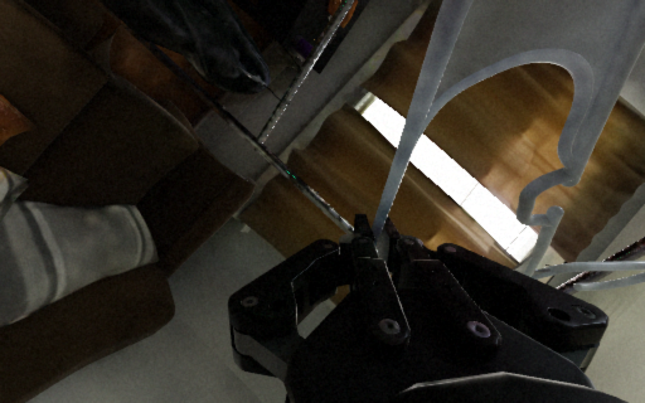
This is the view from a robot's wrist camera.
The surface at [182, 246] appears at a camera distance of 124.2 cm.
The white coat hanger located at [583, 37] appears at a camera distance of 6.2 cm.
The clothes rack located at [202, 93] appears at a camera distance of 69.1 cm.
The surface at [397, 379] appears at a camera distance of 6.3 cm.
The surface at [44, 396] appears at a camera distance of 87.3 cm.
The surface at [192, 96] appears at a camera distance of 155.2 cm.
